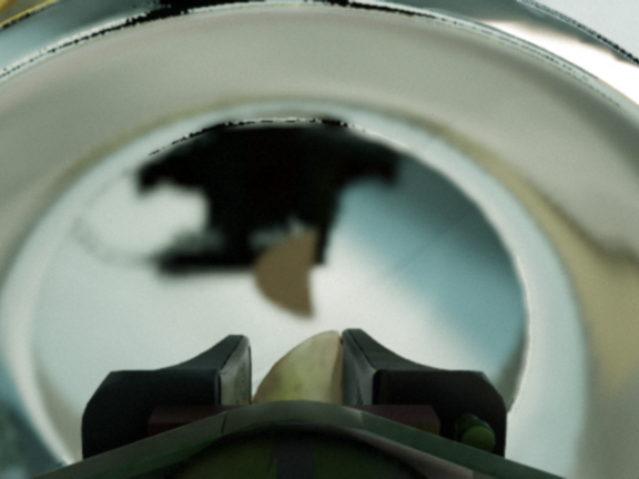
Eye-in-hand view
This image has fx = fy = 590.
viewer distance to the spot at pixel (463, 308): 22.6 cm
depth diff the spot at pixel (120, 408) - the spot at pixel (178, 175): -9.3 cm
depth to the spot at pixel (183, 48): 15.0 cm
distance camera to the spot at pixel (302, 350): 17.3 cm
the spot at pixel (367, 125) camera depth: 19.4 cm
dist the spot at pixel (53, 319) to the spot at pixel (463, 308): 15.2 cm
